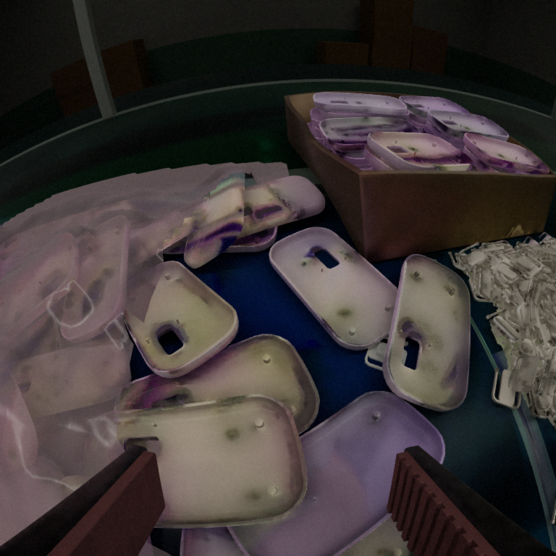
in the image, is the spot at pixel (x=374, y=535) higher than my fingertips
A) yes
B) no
B)
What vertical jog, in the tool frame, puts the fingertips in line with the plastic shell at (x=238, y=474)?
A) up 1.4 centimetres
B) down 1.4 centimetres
B)
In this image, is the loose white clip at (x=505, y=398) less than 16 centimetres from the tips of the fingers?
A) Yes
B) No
A)
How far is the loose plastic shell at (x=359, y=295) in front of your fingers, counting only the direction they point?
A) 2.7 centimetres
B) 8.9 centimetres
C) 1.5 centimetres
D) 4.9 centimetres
B)
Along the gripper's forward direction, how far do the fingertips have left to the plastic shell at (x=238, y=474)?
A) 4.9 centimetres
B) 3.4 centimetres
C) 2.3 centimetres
C)
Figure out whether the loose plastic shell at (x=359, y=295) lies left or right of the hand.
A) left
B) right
B)
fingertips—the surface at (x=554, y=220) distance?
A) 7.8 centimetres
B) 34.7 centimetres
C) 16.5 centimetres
B)
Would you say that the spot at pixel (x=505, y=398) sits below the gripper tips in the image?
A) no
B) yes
A)
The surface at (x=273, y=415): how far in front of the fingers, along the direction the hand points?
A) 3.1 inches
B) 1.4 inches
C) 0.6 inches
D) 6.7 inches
B)
